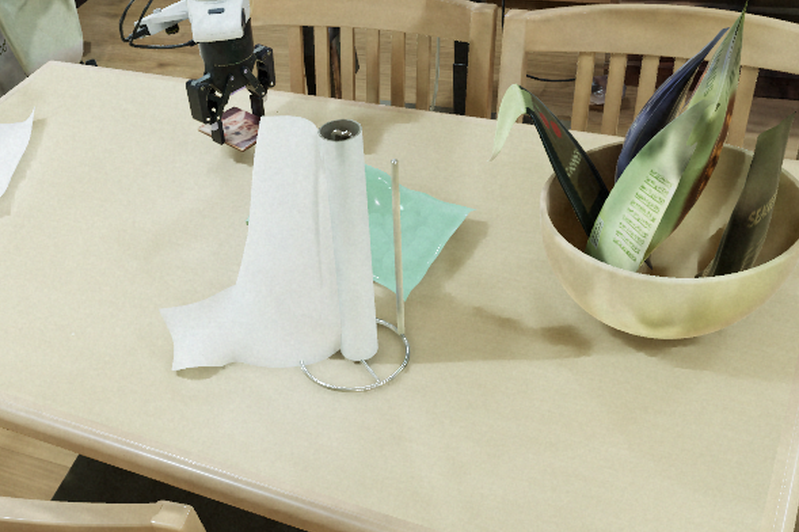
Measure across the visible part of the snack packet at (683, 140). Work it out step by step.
Physical span ≈ 6.4 cm
Endpoints: (664, 127), (716, 164)
Span in pixels = √((716 − 664)² + (164 − 127)²) = 64 px
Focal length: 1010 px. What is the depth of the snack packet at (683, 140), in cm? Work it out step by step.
Depth = focal length × physical span ÷ span in pixels = 1010 × 6.4 ÷ 64 = 101.0 cm
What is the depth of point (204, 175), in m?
1.455
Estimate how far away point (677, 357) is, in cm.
106.4
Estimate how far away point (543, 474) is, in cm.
97.1
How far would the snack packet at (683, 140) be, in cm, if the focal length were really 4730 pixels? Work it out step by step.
Depth = focal length × physical span ÷ span in pixels = 4730 × 6.4 ÷ 64 = 473.0 cm
